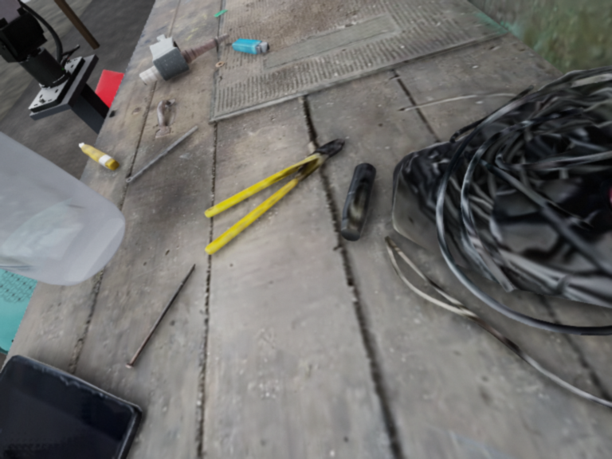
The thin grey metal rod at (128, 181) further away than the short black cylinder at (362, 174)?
yep
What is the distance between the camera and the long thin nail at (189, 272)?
The distance between the lens and the long thin nail at (189, 272) is 28.7 cm.
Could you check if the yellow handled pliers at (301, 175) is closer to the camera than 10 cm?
nope
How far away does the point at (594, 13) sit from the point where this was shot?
From where the picture was taken, the point at (594, 13) is about 27.5 cm away.
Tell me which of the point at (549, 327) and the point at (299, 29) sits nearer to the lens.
The point at (549, 327) and the point at (299, 29) differ in depth, and the closer of them is the point at (549, 327).
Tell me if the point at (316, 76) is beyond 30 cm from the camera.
yep
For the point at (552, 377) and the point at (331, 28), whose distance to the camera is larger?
Between the point at (552, 377) and the point at (331, 28), the more distant from the lens is the point at (331, 28).
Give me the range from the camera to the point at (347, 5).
The depth at the point at (347, 5) is 53.3 cm.
